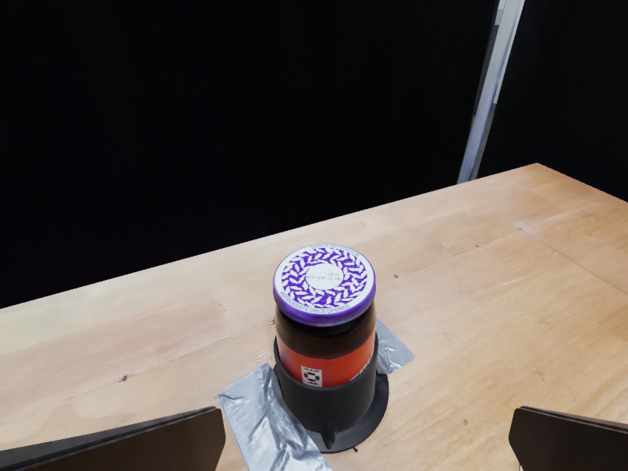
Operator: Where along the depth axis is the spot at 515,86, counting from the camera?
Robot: 678 mm.
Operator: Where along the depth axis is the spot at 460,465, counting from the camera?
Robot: 228 mm.
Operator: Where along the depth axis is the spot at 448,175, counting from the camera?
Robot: 869 mm.
